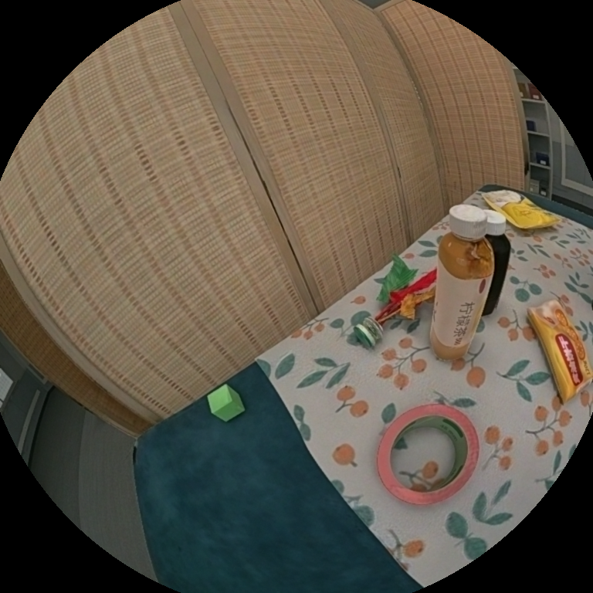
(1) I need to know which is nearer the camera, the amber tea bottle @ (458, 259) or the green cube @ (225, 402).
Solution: The amber tea bottle
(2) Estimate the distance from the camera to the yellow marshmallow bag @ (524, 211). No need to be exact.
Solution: Approximately 30 cm
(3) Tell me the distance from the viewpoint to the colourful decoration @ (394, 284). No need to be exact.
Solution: Approximately 33 cm
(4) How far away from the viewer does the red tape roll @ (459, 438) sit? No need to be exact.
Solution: Approximately 14 cm
